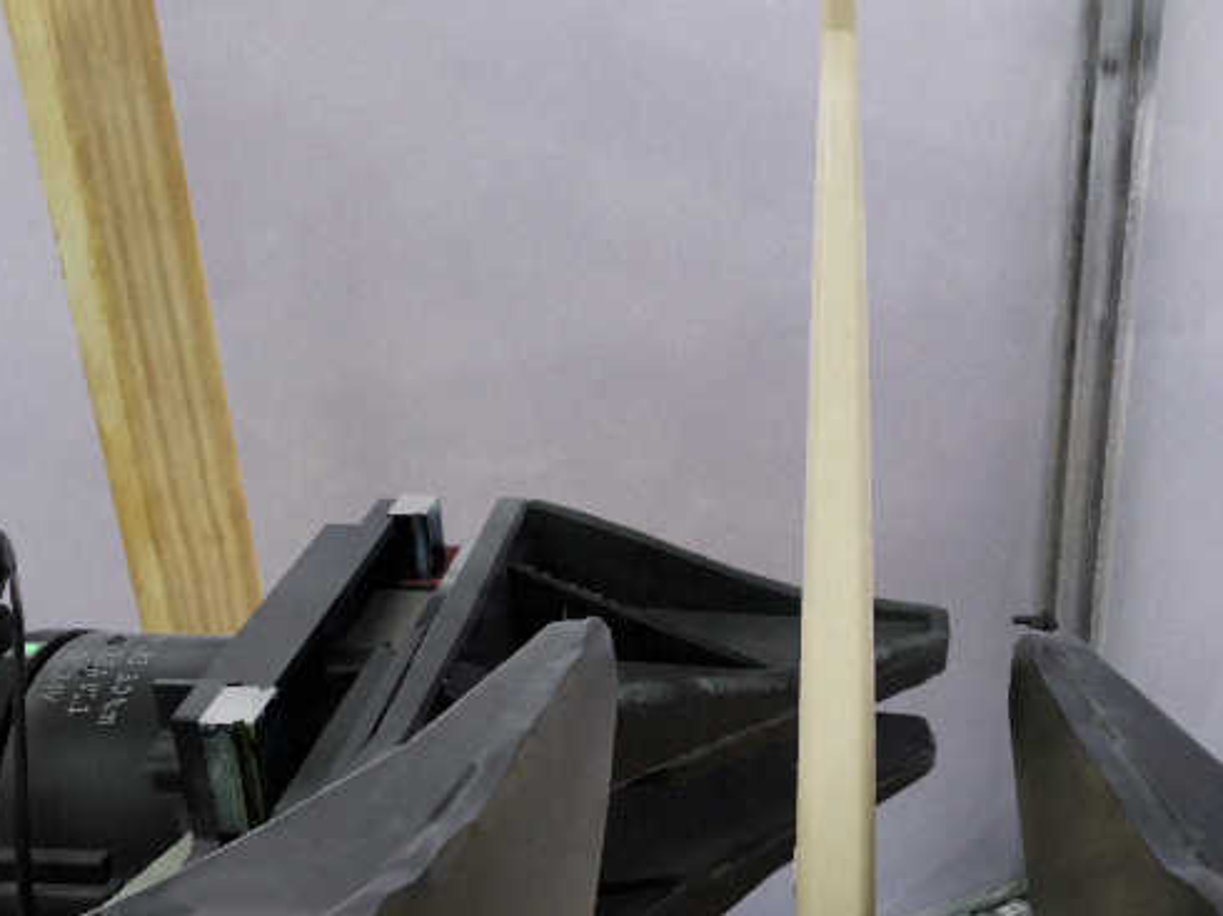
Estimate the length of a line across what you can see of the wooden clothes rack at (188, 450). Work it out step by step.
Actual span: about 4.8 cm
Edges: (73, 326), (208, 297)
Span in the image = sqrt((208 - 73)^2 + (326 - 297)^2) = 138 px
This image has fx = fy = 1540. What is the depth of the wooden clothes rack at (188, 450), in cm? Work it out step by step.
Distance = focal length * actual span / span in the image = 1540 * 4.8 / 138 = 53.6 cm
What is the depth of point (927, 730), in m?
0.280
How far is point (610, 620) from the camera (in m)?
0.252
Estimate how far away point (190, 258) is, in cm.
52.9
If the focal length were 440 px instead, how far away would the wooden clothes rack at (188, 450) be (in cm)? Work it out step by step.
Distance = focal length * actual span / span in the image = 440 * 4.8 / 138 = 15.3 cm
